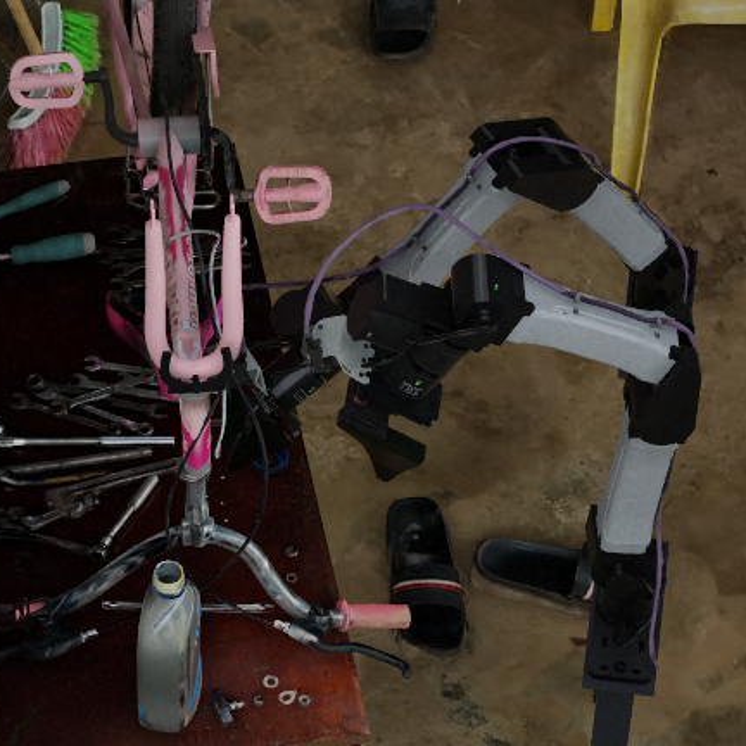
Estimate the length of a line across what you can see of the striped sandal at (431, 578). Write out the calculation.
Actual span ≈ 9.9 cm
Edge pixels: (388, 581), (460, 577)
Span in the image = √((460 - 388)² + (581 - 577)²) = 72 px
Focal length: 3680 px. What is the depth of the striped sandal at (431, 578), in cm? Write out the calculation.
Depth = focal length × actual span / span in the image = 3680 × 9.9 / 72 = 506.0 cm
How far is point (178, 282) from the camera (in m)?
4.016
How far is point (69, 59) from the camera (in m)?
4.154
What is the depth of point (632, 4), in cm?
537.3
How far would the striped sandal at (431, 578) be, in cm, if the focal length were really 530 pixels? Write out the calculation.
Depth = focal length × actual span / span in the image = 530 × 9.9 / 72 = 72.9 cm
